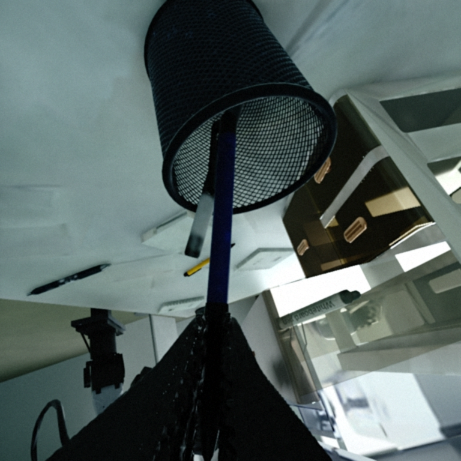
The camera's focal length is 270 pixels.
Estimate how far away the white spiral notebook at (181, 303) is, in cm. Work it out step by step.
Actual span ≈ 11.7 cm
Edge pixels: (158, 308), (202, 300)
Apparent span = √((202 - 158)² + (308 - 300)²) = 45 px
Depth = focal length × actual span / apparent span = 270 × 11.7 / 45 = 70.2 cm
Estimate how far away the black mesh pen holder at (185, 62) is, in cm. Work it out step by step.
Actual span ≈ 7.3 cm
Edge pixels: (155, 114), (314, 90)
Apparent span = √((314 - 155)² + (114 - 90)²) = 161 px
Depth = focal length × actual span / apparent span = 270 × 7.3 / 161 = 12.2 cm
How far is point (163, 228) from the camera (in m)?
0.33
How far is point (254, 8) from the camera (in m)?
0.15
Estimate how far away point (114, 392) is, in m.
0.61
